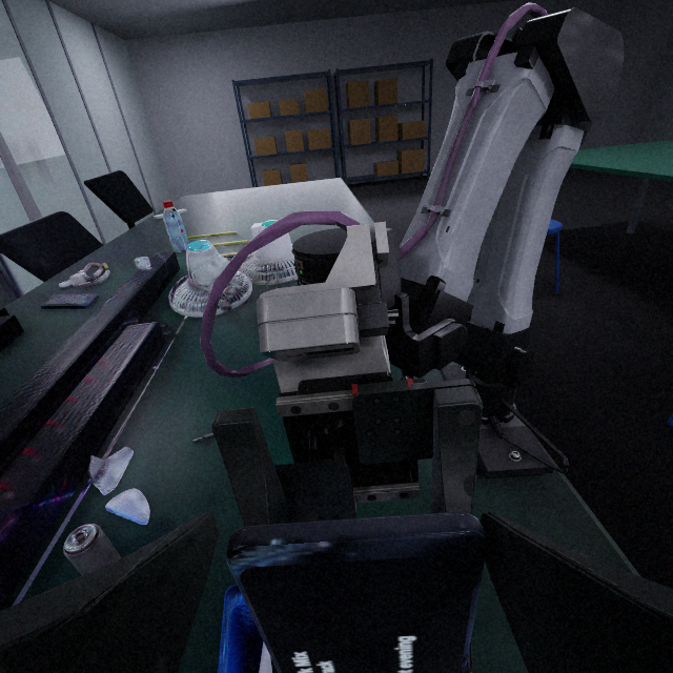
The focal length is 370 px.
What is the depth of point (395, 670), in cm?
15.1
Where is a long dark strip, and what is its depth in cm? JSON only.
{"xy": [25, 482], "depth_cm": 42.9}
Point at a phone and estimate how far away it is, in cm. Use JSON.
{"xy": [86, 301], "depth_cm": 104.6}
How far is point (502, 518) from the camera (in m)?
0.110
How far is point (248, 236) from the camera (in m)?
1.572
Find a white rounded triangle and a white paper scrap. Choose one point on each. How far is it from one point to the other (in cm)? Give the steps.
White rounded triangle: at (125, 506), depth ≈ 44.5 cm
White paper scrap: at (109, 471), depth ≈ 48.9 cm
Gap in the image plane ≈ 5.3 cm
Depth gap = 48.9 − 44.5 = 4.4 cm
Straight-line distance = √(gap in the image plane² + depth gap²) = √(5.3² + 4.4²) = 6.9 cm
